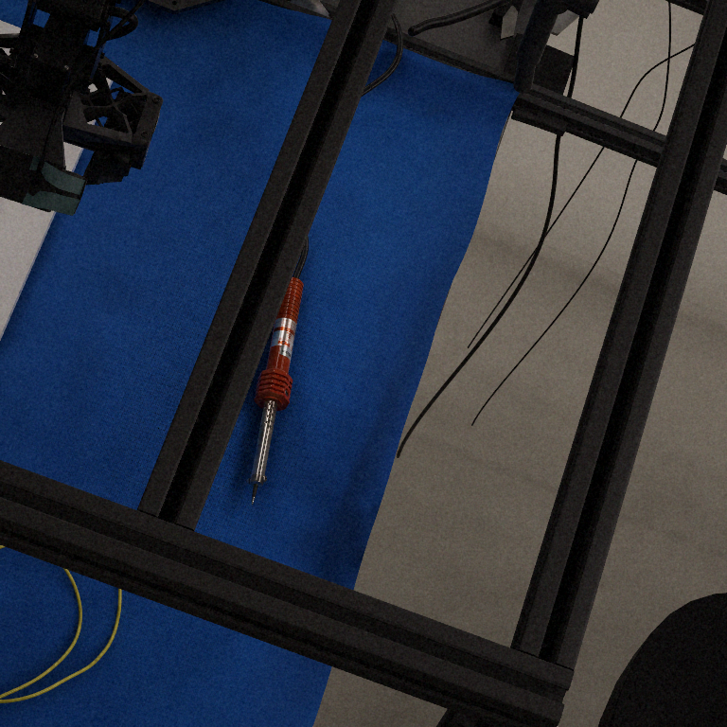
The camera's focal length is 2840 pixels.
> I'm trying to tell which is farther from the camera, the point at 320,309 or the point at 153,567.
point at 320,309
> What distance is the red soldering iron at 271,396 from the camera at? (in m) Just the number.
2.11
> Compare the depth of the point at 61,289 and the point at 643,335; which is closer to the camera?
point at 643,335
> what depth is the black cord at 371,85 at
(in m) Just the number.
2.27
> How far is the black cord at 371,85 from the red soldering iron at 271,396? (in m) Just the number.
0.30
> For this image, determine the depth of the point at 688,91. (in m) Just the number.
1.06
